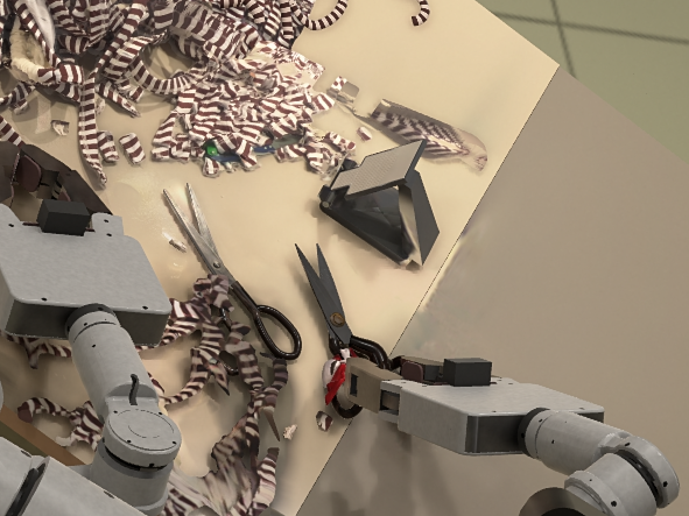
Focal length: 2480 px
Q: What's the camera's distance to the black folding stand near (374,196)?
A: The black folding stand near (374,196) sits about 2.61 metres away.
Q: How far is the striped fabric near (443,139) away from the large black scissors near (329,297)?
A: I get 0.29 metres.
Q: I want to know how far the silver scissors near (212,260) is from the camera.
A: Estimated at 2.48 metres.
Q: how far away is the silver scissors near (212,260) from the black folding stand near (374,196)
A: approx 0.22 metres
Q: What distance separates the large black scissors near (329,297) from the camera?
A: Somewhere near 2.51 metres.
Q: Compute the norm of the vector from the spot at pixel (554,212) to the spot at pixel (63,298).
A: Somewhere around 0.74 metres.
